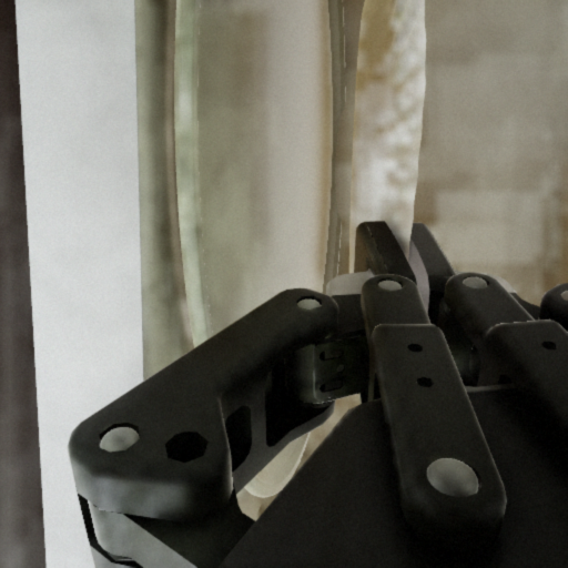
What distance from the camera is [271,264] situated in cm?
24.1

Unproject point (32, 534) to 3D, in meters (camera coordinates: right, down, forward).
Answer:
(-0.075, 0.075, 0.179)

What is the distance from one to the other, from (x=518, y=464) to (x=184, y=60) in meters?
0.10

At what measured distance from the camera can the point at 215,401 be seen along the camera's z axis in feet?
0.30

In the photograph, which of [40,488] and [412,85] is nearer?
[412,85]

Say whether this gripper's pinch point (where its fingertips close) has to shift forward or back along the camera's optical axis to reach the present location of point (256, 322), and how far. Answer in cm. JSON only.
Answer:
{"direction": "back", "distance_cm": 5.8}

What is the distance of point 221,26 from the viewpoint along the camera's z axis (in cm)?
16.6

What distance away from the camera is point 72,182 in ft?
0.45

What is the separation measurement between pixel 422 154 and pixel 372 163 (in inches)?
10.21

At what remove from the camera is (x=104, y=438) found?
82mm

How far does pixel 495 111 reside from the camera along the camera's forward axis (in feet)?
1.32

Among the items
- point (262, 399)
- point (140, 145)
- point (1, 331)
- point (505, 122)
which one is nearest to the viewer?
point (262, 399)

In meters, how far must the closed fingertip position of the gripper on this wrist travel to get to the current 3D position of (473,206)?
0.27

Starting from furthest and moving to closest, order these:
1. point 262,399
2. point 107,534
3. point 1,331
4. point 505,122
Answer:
point 505,122 > point 1,331 > point 262,399 > point 107,534

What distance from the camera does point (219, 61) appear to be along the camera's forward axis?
0.17 m

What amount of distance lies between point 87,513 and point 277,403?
4.7 cm

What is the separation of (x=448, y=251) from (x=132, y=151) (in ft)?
1.07

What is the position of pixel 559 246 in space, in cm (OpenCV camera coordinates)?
(18.8, -2.5, 40.5)

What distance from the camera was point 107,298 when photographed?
0.14 m

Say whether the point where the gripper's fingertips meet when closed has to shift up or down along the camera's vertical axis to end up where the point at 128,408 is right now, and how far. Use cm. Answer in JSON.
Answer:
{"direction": "down", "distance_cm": 2.7}

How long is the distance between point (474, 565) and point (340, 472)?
0.02 m

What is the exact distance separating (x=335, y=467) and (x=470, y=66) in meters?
0.38

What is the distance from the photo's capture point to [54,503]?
0.494 feet

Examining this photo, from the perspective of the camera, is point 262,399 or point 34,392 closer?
point 262,399

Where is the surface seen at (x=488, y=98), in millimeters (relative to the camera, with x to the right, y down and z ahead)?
(138, -125, 401)

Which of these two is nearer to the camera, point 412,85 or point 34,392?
point 412,85

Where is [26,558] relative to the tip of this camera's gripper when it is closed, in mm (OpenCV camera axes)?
(-105, 90, 7)
